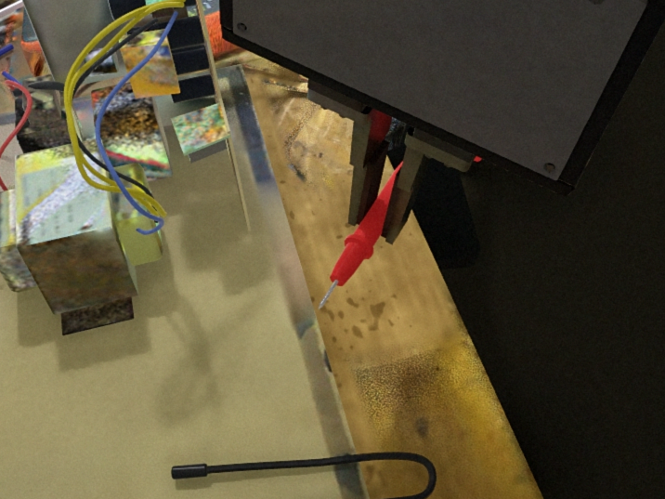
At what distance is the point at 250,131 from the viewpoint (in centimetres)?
52.3

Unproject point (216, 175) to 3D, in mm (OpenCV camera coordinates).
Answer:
(-69, -44, 501)

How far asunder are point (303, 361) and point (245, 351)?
0.030m

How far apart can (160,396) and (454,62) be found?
22.8 centimetres

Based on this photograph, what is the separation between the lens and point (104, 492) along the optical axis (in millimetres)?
379

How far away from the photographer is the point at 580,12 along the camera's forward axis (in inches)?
9.22

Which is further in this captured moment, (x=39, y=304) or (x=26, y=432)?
(x=39, y=304)

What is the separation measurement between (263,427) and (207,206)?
5.78 inches

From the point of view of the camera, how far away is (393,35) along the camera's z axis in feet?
0.899

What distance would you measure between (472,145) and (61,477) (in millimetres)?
241

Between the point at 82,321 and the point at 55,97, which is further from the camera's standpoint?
the point at 55,97

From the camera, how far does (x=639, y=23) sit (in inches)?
8.97

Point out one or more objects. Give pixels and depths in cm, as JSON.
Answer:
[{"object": "red multimeter probe", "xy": [345, 269], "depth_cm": 36.8}]

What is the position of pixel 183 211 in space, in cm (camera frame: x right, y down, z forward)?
(-8.6, -2.2, 48.4)

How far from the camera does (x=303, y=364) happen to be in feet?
1.363

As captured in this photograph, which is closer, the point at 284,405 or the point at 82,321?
the point at 284,405

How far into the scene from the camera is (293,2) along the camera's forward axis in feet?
0.935

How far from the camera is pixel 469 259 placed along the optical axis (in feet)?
2.654
